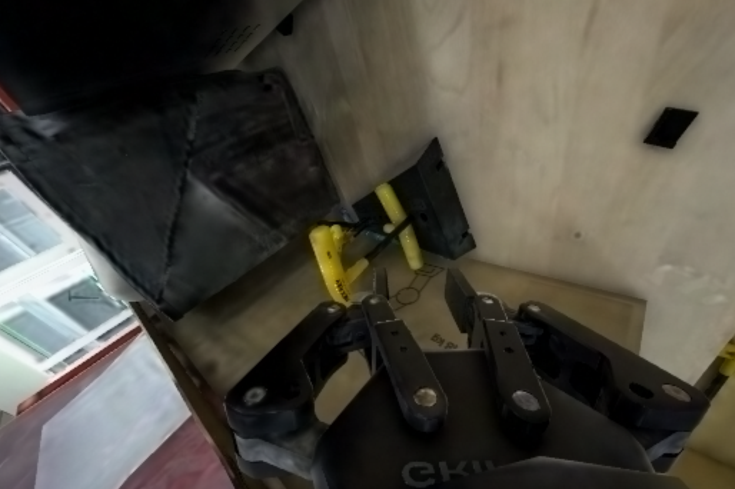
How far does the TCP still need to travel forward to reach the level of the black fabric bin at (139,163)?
182 millimetres
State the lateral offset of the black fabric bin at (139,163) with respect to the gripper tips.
Left 291 millimetres
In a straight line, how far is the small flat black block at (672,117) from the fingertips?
217 millimetres
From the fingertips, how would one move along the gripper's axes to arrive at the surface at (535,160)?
Right 133 millimetres / up 65 millimetres / forward 124 millimetres
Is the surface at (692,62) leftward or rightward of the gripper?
Right
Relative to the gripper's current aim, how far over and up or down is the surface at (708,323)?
Right 288 millimetres / down 76 millimetres
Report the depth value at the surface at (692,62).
176 millimetres
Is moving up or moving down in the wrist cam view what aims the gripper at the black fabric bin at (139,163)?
Up
